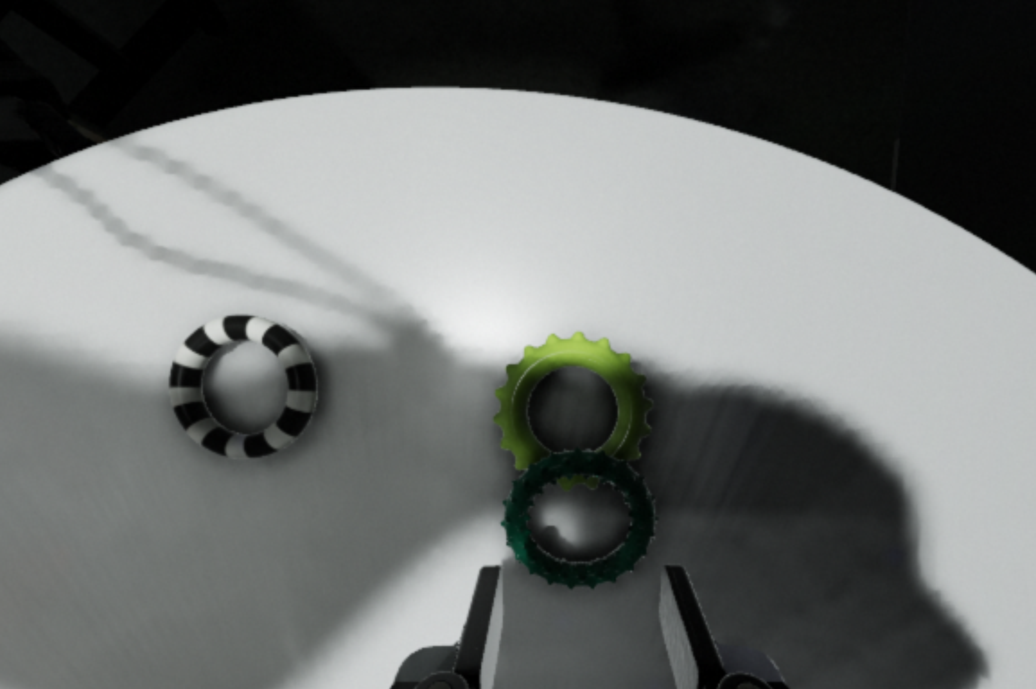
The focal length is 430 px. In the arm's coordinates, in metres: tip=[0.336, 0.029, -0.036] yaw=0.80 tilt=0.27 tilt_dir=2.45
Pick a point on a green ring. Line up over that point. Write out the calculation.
Green ring: at (589, 576)
Spot straight below the gripper: (578, 529)
Offset right in the image ~ 0.004 m
Offset up in the image ~ -0.017 m
Image right, in the arm's axes = (cos(yaw), sin(yaw)) = (cos(0.80), sin(0.80)) = (0.697, 0.717)
Image up, in the arm's axes = (-sin(yaw), cos(yaw)) = (-0.717, 0.697)
Move = offset right * image right + offset up * image up = 0.004 * (0.697, 0.717) + (-0.017) * (-0.717, 0.697) = (0.015, -0.009) m
New position = tip + move = (0.336, 0.029) + (0.015, -0.009) = (0.351, 0.020) m
Length of the move = sqrt(0.015**2 + (-0.009)**2) = 0.017 m
Lined up before moving (within 0.02 m)? 0.017 < 0.02, so yes
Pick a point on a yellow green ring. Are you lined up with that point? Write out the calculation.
Yellow green ring: at (528, 447)
Spot straight below the gripper: (578, 529)
Offset right in the image ~ -0.020 m
Offset up in the image ~ 0.036 m
Image right, in the arm's axes = (cos(yaw), sin(yaw)) = (cos(0.80), sin(0.80)) = (0.697, 0.717)
Image up, in the arm's axes = (-sin(yaw), cos(yaw)) = (-0.717, 0.697)
Move = offset right * image right + offset up * image up = -0.020 * (0.697, 0.717) + 0.036 * (-0.717, 0.697) = (-0.040, 0.011) m
New position = tip + move = (0.336, 0.029) + (-0.040, 0.011) = (0.296, 0.040) m
Length of the move = sqrt((-0.040)**2 + 0.011**2) = 0.041 m
Lined up (within 0.02 m)? 0.041 >= 0.02, so no
